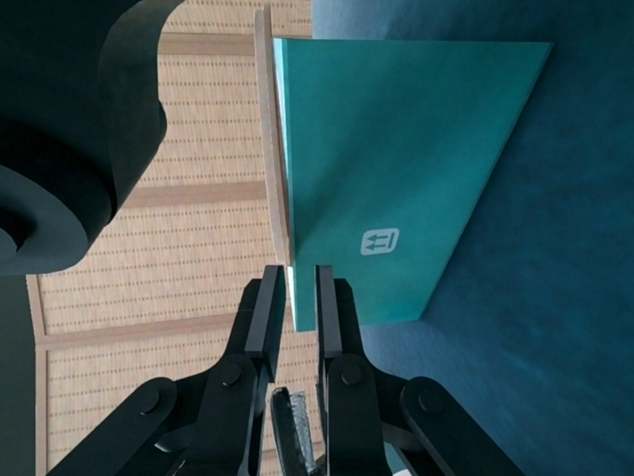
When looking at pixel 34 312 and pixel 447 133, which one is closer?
pixel 447 133

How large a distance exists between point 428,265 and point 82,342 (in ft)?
4.13

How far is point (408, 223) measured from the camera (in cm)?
13.0

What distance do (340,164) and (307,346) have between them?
40.04 inches

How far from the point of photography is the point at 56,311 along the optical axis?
90.3 cm

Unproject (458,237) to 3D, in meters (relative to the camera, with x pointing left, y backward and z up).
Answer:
(-0.080, -0.143, 0.000)

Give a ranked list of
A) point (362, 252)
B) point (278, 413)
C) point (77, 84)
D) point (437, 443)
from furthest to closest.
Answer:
point (278, 413) > point (362, 252) > point (437, 443) > point (77, 84)

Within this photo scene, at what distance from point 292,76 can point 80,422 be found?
1375 millimetres

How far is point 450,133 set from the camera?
10.2 centimetres

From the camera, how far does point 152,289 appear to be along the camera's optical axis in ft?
3.09

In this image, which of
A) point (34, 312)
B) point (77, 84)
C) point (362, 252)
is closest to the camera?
point (77, 84)

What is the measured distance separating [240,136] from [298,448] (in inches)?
37.64

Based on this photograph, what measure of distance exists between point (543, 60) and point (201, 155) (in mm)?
1015

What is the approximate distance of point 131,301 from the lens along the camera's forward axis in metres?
0.93

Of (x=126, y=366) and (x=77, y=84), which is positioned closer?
(x=77, y=84)

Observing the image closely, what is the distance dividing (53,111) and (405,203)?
0.395ft

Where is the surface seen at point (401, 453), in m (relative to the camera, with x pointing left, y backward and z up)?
(-0.023, -0.069, -0.059)

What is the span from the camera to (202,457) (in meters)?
0.05

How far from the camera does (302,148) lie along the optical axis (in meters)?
0.10

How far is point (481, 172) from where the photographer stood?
11.7 cm

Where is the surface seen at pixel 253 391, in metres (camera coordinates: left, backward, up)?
(0.016, -0.062, -0.038)

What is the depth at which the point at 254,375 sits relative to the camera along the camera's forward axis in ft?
0.21

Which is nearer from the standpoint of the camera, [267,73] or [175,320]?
[267,73]
